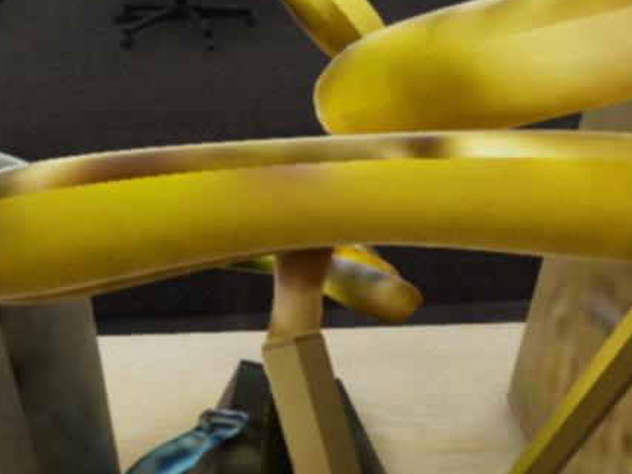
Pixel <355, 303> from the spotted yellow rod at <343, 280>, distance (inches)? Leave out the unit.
0.3

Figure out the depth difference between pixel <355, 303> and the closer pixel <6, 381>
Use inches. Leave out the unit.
1.5

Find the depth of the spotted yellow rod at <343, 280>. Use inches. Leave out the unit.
8.7

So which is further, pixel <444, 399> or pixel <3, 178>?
pixel <444, 399>

